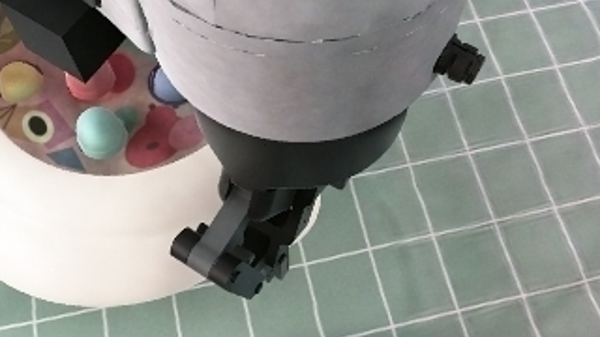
camera to the surface at (242, 154) distance pls
Use inches. Answer in a sentence.

The surface at (242, 154) is at a depth of 8.5 in.

camera to the surface at (486, 285) distance pls
Use inches. Answer in a sentence.

The surface at (486, 285) is at a depth of 15.8 in.

camera to the surface at (299, 94) distance pls
Use inches. Answer in a sentence.

The surface at (299, 94) is at a depth of 6.4 in.

camera to the surface at (224, 88) distance pls
Use inches. Answer in a sentence.

The surface at (224, 88) is at a depth of 6.6 in.

camera to the surface at (480, 105) distance pls
Use inches. Answer in a sentence.

The surface at (480, 105) is at a depth of 17.8 in.

camera to the surface at (250, 137) distance pls
Use inches. Answer in a sentence.

The surface at (250, 137) is at a depth of 7.9 in.

